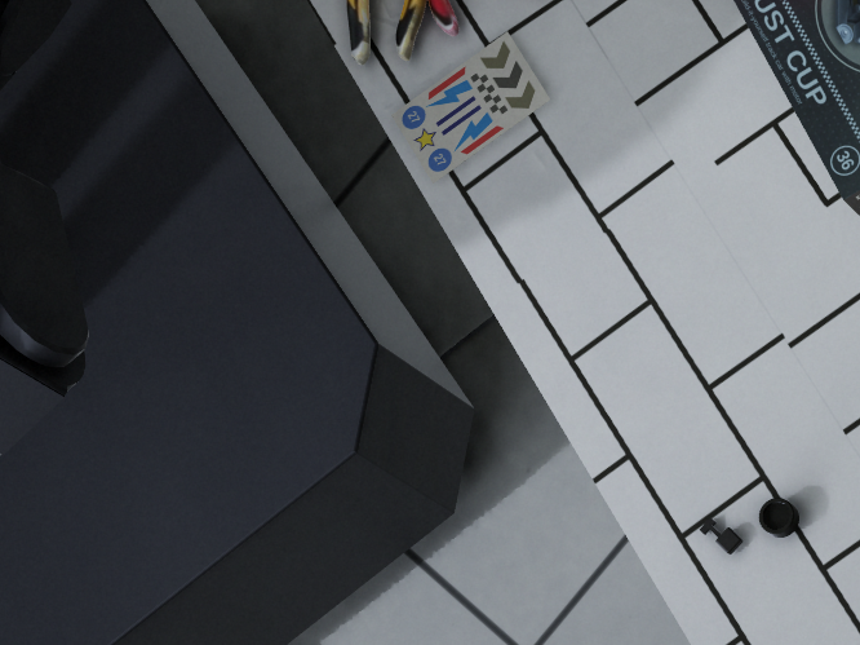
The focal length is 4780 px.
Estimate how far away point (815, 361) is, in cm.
310.9
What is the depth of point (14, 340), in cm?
301.8
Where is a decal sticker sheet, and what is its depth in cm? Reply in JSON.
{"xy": [505, 84], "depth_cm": 324.1}
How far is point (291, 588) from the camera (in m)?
3.801
